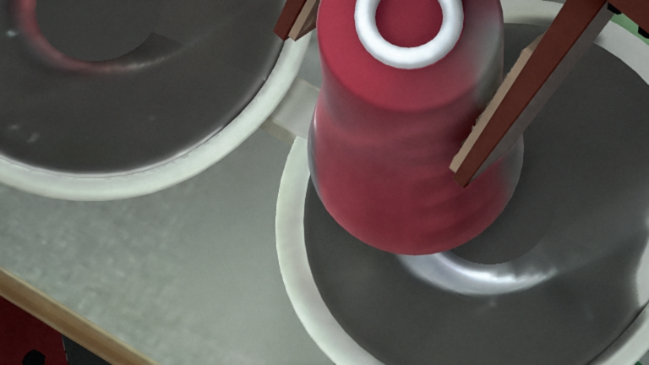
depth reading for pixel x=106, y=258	0.780 metres
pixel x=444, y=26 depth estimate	0.479 metres
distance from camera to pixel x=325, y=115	0.539 metres
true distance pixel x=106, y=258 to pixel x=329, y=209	0.216 metres
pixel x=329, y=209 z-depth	0.579 metres
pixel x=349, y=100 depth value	0.491 metres
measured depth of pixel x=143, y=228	0.784 metres
